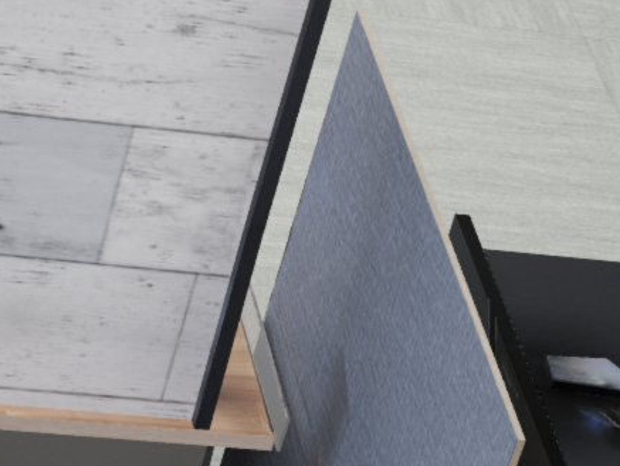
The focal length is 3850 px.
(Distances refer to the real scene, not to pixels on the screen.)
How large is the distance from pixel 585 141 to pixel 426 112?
17.4 cm

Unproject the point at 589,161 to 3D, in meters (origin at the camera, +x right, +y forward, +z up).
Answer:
(0.291, 4.026, 0.075)

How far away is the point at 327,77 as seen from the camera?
403.2 centimetres

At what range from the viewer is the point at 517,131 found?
403.9 centimetres

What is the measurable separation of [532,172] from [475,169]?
64mm

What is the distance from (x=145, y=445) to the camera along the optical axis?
2568 millimetres

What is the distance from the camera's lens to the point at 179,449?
2576mm

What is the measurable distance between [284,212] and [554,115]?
0.416 metres

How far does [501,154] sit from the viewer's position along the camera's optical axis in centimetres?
399.3

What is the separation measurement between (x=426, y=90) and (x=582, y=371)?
138.8 cm

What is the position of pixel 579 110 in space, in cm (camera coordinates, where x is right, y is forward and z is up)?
(28.7, 410.8, 13.1)

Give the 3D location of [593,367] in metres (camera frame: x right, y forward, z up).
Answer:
(0.199, 2.706, -0.094)

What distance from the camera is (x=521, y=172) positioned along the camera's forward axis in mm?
3972

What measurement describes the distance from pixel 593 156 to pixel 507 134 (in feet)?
0.308

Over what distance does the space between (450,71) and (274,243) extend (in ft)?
1.452

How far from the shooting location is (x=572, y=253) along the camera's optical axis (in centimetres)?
386.8

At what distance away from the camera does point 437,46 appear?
4145 millimetres

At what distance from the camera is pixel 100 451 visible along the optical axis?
2.564 meters

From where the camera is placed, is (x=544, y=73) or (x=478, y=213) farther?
(x=544, y=73)
